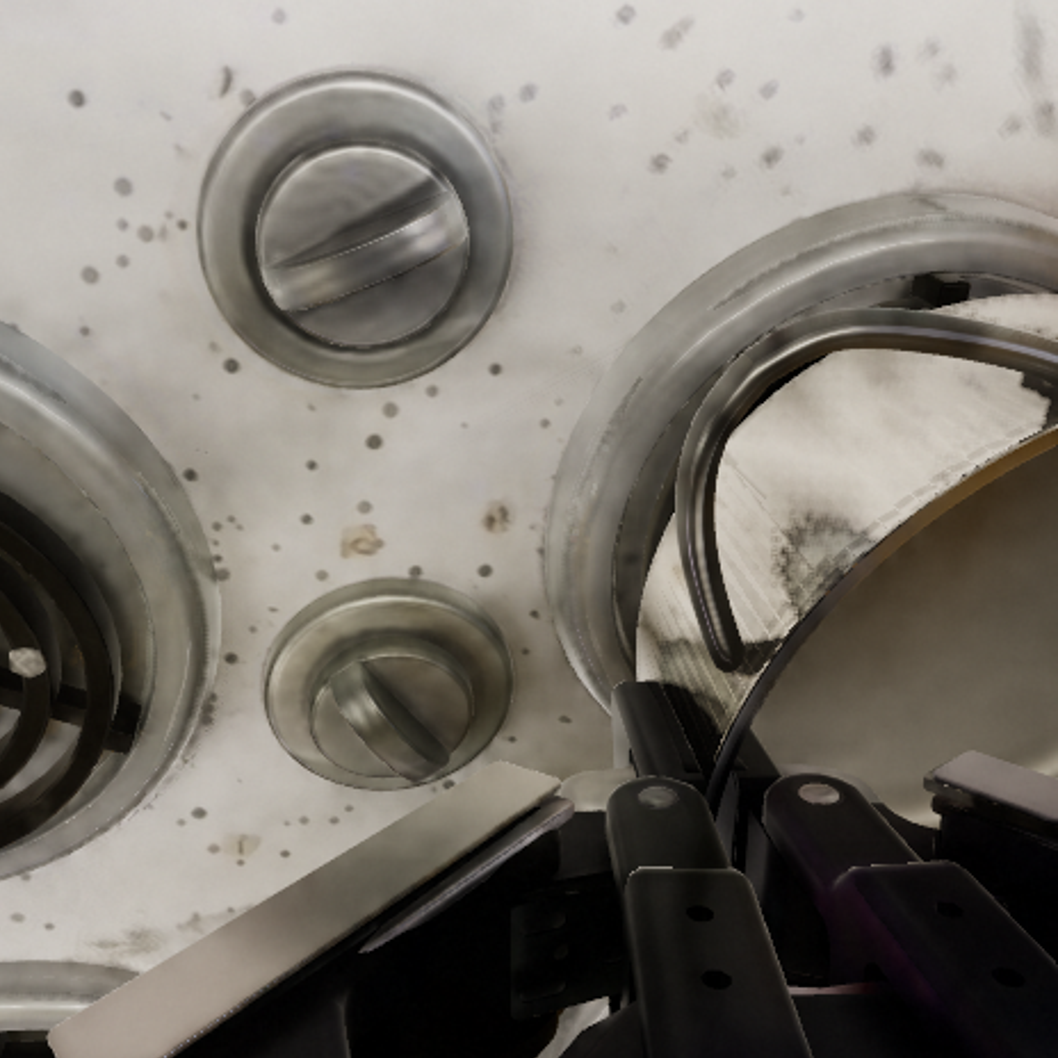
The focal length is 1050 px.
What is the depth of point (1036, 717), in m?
0.213
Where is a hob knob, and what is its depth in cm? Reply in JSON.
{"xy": [372, 277], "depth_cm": 16.3}
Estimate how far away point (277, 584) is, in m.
0.211
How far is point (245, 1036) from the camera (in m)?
0.084
